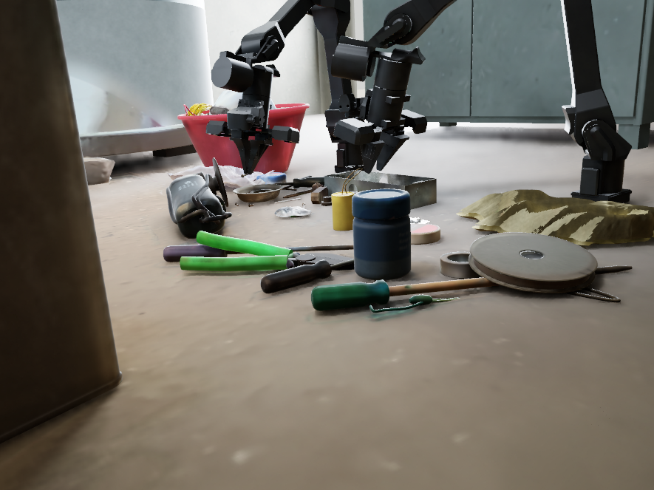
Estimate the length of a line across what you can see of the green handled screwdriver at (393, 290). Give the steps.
Actual size ≈ 19.4 cm
Endpoints: (311, 299), (490, 281)
Apparent size = √((490 - 311)² + (299 - 281)²) = 180 px
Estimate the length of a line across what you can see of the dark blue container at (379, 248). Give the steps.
Actual size ≈ 6.5 cm
Endpoints: (354, 249), (410, 247)
Apparent size = √((410 - 354)² + (249 - 247)²) = 56 px
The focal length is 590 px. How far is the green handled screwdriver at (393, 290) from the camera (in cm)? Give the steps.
Distance from the camera = focal length · actual size / apparent size = 590 · 19.4 / 180 = 63.6 cm
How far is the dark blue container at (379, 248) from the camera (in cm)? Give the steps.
Distance from the camera = focal length · actual size / apparent size = 590 · 6.5 / 56 = 68.5 cm
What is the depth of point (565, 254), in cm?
63.9
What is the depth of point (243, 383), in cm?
47.8
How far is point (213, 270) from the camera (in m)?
0.764
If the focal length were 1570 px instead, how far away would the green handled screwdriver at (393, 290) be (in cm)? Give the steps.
Distance from the camera = focal length · actual size / apparent size = 1570 · 19.4 / 180 = 169.2 cm
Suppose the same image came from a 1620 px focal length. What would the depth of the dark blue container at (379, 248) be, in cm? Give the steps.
Distance from the camera = focal length · actual size / apparent size = 1620 · 6.5 / 56 = 188.0 cm
